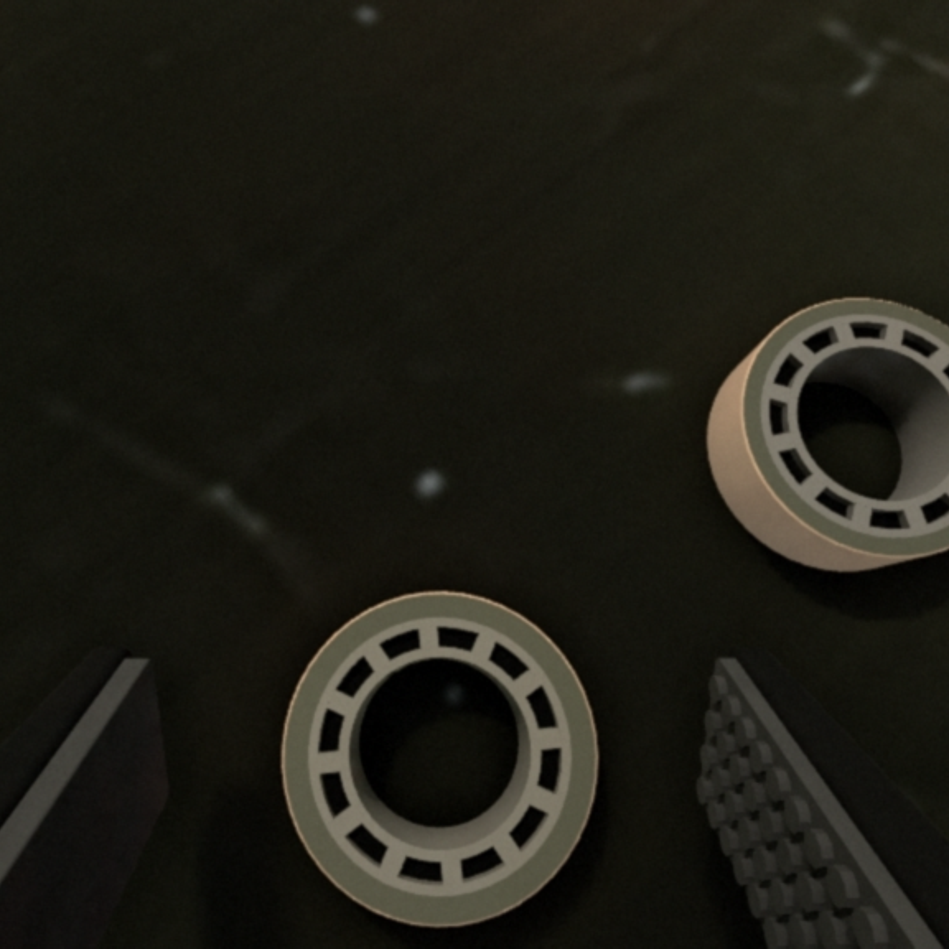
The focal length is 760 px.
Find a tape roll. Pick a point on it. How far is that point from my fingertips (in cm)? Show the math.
Where the fingertips would meet: at (430, 685), depth ≈ 10.3 cm
Tape roll: at (476, 860), depth ≈ 10.4 cm
Forward = object depth − fingertip depth = 10.4 − 10.3 = 0.1 cm
Right of the fingertips ≈ 0.6 cm
Down from the fingertips ≈ 2.4 cm
Distance = √(forward² + right² + down²) = √(0.1² + 0.6² + 2.4²) = 2.5 cm
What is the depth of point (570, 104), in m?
0.151
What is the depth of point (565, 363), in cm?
13.7
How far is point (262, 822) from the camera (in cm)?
11.7
